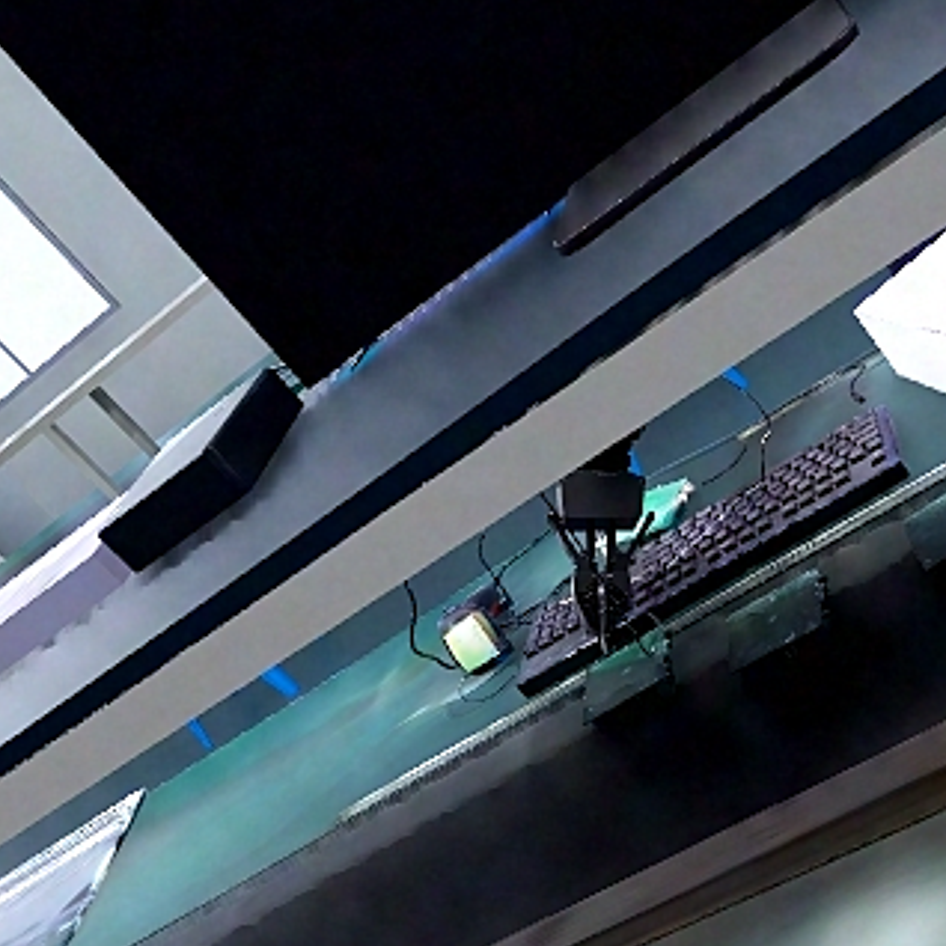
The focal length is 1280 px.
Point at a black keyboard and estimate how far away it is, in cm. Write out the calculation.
Location: (819, 480)
Edge pixels: (523, 656), (898, 437)
Apparent size = √((898 − 523)² + (656 − 437)²) = 434 px
Real size ≈ 44.0 cm
Distance from the camera = focal length × real size ÷ apparent size = 1280 × 44.0 ÷ 434 = 129.8 cm
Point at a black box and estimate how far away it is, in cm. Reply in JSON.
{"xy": [197, 465], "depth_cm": 92.2}
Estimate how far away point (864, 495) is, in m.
1.18
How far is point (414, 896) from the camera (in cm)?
119.0
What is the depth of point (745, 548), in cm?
121.7
